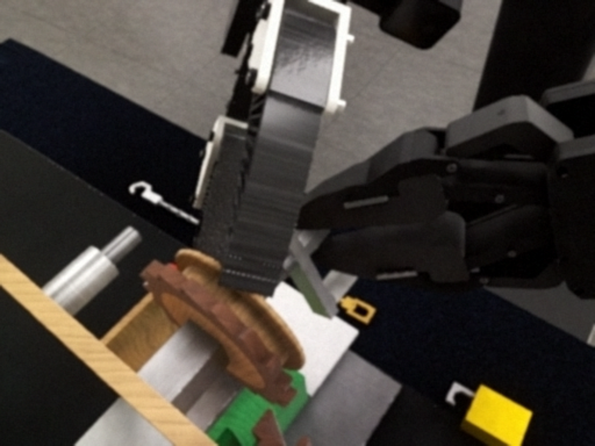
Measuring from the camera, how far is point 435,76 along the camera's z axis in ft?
6.036

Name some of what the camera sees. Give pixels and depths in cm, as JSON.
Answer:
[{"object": "wheel", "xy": [267, 352], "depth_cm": 21.7}, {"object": "chain", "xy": [148, 195], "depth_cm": 61.1}, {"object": "weight", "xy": [502, 429], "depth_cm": 41.2}]

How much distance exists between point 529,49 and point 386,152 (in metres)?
0.649

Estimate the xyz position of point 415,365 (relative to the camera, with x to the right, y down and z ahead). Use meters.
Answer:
(0.111, 0.134, 0.473)

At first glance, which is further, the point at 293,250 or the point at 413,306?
the point at 413,306

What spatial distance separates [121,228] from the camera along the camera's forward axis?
592mm

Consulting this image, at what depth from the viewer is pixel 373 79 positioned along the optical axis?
72.88 inches

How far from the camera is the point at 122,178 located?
25.32 inches

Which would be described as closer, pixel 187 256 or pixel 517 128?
pixel 517 128

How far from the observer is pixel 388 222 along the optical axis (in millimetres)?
248

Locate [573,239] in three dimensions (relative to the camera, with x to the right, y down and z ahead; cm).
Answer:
(11.4, 0.7, 20.8)

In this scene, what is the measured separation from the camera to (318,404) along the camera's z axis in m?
0.441

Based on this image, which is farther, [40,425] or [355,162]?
[355,162]

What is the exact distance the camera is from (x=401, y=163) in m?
0.221

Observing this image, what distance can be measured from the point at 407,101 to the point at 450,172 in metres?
1.632

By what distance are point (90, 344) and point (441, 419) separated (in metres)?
0.357

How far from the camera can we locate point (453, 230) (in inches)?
10.03

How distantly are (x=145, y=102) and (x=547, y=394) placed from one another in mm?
1719
